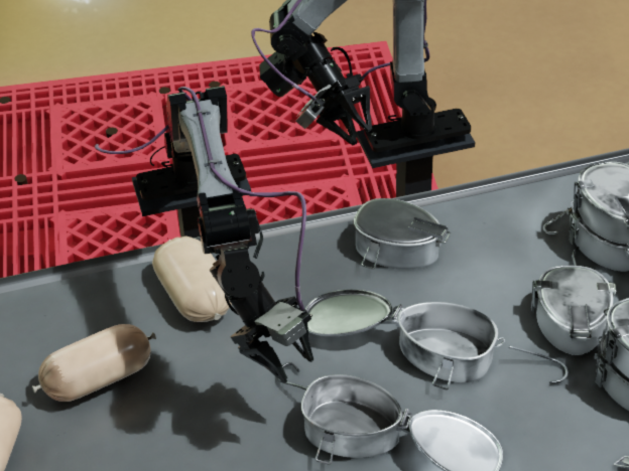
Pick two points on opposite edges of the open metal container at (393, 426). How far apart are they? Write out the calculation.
Real size ≈ 30.9 cm
Endpoints: (303, 415), (497, 439)
Apparent size = √((497 - 303)² + (439 - 415)²) = 195 px
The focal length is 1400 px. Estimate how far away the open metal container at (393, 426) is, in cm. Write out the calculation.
Depth = focal length · real size / apparent size = 1400 · 30.9 / 195 = 221.8 cm
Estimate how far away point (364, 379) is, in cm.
222.3
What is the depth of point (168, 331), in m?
2.404
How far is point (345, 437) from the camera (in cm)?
215.5
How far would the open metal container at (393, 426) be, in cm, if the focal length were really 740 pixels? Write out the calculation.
Depth = focal length · real size / apparent size = 740 · 30.9 / 195 = 117.3 cm
